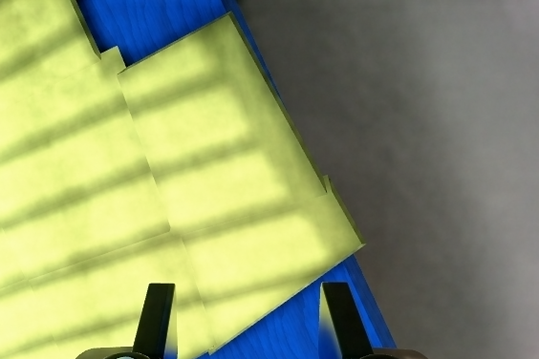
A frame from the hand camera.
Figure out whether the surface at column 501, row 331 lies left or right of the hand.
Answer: right
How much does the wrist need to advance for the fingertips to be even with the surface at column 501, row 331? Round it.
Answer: approx. 6in
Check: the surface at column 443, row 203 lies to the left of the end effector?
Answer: no
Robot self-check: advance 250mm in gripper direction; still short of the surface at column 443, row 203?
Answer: no
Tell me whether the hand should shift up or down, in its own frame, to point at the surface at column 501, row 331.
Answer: down
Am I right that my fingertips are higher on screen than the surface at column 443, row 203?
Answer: no
